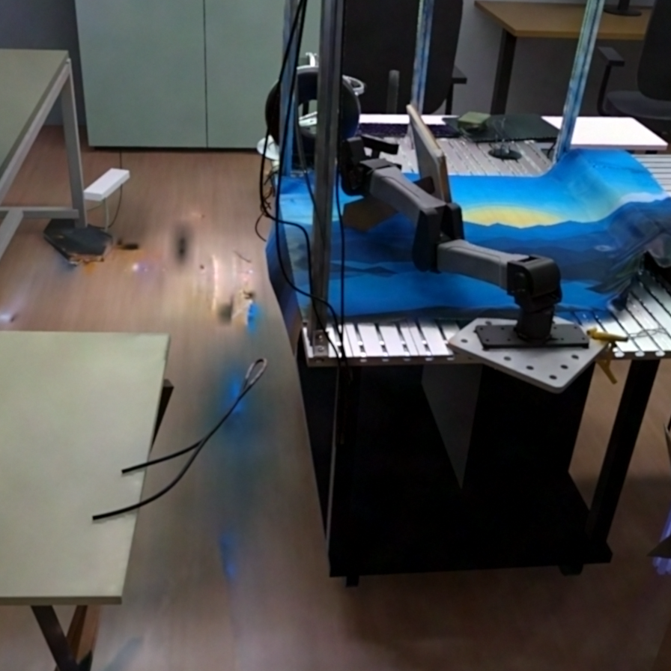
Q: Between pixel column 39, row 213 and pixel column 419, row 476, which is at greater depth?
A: pixel column 39, row 213
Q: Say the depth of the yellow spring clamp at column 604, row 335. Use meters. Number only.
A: 1.59
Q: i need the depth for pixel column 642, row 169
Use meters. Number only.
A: 2.24
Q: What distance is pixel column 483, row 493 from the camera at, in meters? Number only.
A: 2.16
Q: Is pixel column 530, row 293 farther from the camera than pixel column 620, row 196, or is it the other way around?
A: pixel column 620, row 196
